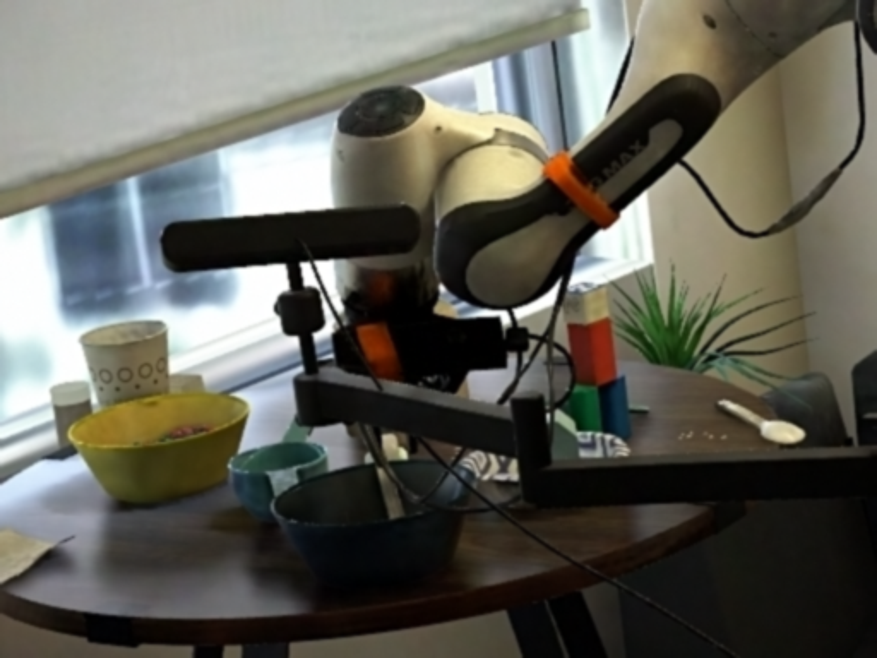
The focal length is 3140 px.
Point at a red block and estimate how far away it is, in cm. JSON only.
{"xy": [602, 353], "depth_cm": 290.7}
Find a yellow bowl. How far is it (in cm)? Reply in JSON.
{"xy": [117, 427], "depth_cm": 304.1}
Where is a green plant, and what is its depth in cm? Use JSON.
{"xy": [672, 353], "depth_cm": 400.2}
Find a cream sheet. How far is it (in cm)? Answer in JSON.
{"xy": [23, 549], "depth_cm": 284.9}
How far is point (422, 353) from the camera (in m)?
2.529
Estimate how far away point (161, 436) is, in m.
3.054
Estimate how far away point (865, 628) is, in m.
4.215
